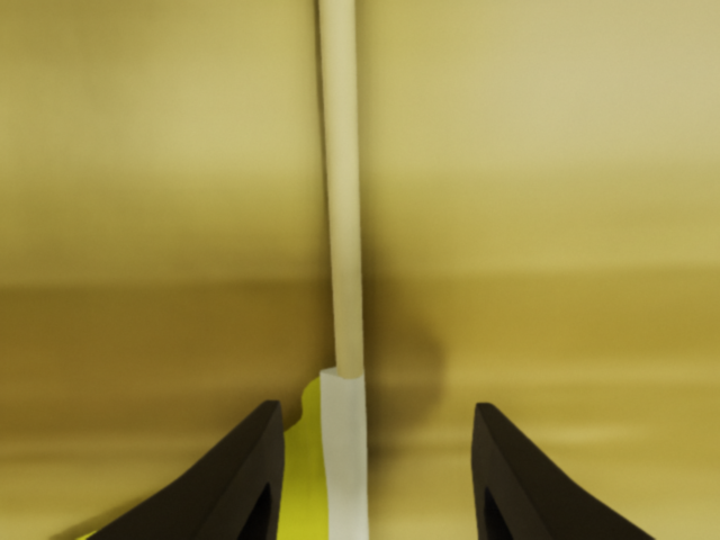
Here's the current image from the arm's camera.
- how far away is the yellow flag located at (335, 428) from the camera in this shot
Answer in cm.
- 13.1 cm
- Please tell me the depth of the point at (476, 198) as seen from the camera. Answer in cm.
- 11.2 cm
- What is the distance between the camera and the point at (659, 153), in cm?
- 10.8 cm
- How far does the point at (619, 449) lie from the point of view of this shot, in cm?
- 13.8 cm
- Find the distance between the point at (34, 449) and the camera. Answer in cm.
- 14.3 cm
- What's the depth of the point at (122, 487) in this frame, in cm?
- 14.8 cm
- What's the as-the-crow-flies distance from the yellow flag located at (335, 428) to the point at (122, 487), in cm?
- 5.8 cm
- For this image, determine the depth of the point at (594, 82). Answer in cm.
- 10.3 cm
